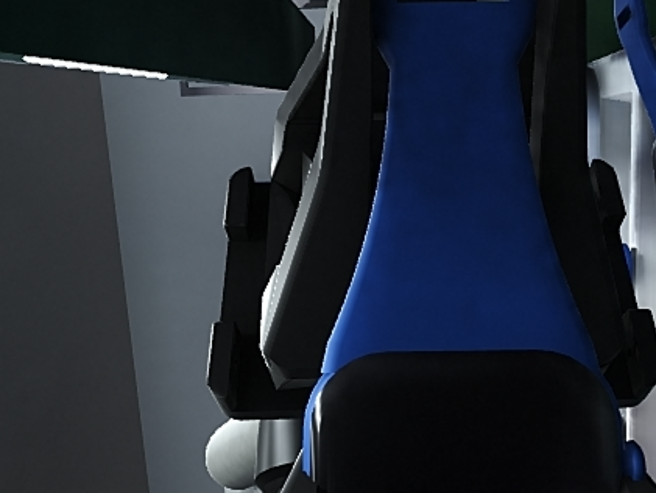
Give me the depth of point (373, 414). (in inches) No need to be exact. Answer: 4 in
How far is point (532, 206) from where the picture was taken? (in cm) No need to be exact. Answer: 10 cm
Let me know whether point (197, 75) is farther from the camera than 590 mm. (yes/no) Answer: Yes
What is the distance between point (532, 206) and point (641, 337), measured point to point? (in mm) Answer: 78 mm
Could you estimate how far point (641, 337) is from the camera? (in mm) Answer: 155 mm
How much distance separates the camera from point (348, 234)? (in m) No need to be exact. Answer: 0.12 m
